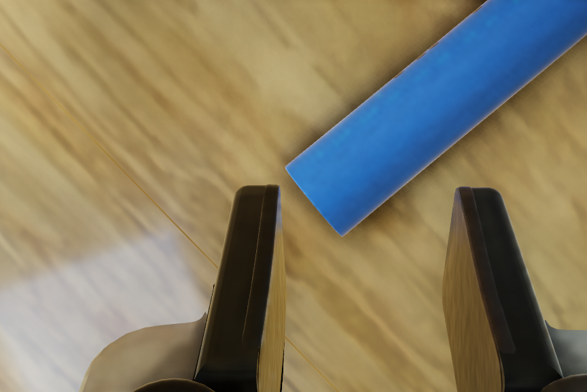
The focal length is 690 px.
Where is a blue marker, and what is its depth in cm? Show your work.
Pixel: (404, 113)
Edge pixels: (427, 50), (484, 119)
Span in pixels = √((484 − 427)² + (119 − 50)²) = 89 px
True span ≈ 1.7 cm
Depth = focal length × true span / span in pixels = 690 × 1.7 / 89 = 13.2 cm
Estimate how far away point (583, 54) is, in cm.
15.0
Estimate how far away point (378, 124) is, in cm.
12.9
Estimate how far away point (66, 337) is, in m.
0.145
